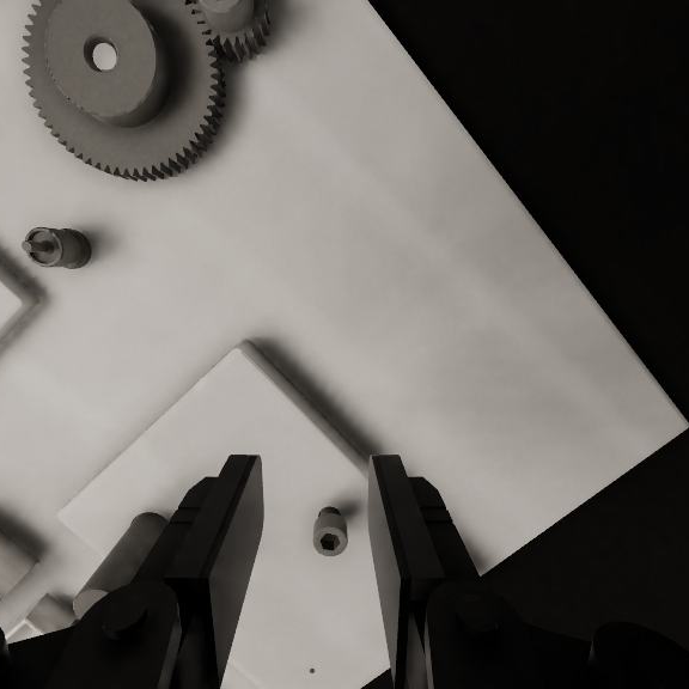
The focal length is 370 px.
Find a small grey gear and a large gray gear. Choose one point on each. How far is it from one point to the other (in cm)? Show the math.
Small grey gear: pixel (244, 37), depth ~ 11.8 cm
Large gray gear: pixel (121, 115), depth ~ 11.5 cm
Gap across the image ~ 4.6 cm
Depth gap = 11.8 - 11.5 = 0.3 cm
Distance = sqrt(gap across the image**2 + depth gap**2) = sqrt(4.6**2 + 0.3**2) = 4.6 cm
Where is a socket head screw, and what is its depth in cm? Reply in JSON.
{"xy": [330, 517], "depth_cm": 14.0}
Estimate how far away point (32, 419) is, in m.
0.156
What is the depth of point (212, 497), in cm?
7.2
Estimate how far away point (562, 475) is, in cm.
16.1
